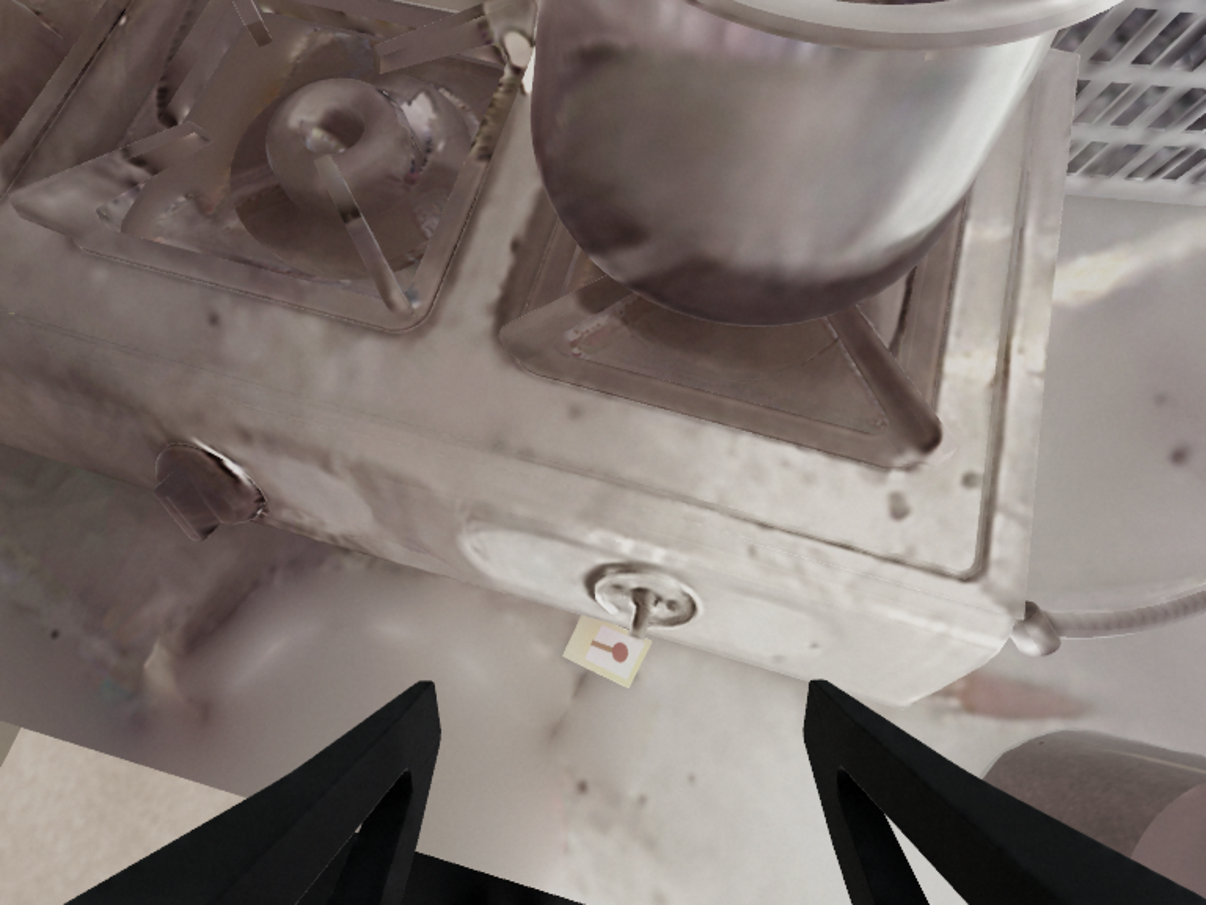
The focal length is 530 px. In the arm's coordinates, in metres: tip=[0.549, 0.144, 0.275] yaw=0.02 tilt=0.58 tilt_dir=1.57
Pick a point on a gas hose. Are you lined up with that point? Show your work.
Gas hose: at (1037, 629)
Going straight down, the gripper lands at: (608, 627)
Gap right in the picture ~ 0.181 m
Gap up in the picture ~ 0.006 m
Picture right, in the arm's axes = (cos(yaw), sin(yaw)) = (cos(0.02), sin(0.02)) = (1.000, 0.020)
Picture up, in the arm's axes = (-sin(yaw), cos(yaw)) = (-0.020, 1.000)
Move = gap right * picture right + gap up * picture up = 0.181 * (1.000, 0.020) + 0.006 * (-0.020, 1.000) = (0.181, 0.010) m
New position = tip + move = (0.549, 0.144) + (0.181, 0.010) = (0.730, 0.154) m
Distance to move = sqrt(0.181**2 + 0.010**2) = 0.181 m
Lined up (within 0.02 m)? 0.181 >= 0.02, so no
